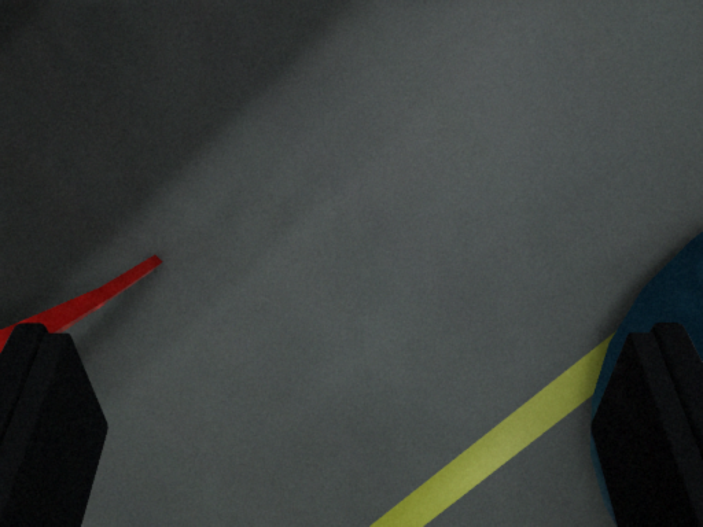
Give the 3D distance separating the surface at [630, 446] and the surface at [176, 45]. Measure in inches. Around 29.8 in, point to point.
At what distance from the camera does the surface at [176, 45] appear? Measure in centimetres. Maybe 77.1 cm.
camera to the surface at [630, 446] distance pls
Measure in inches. 3.7 in, roughly.
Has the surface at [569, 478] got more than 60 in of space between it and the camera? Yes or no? no
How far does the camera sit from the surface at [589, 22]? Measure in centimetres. 76.4 cm.
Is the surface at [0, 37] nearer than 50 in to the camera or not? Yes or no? yes
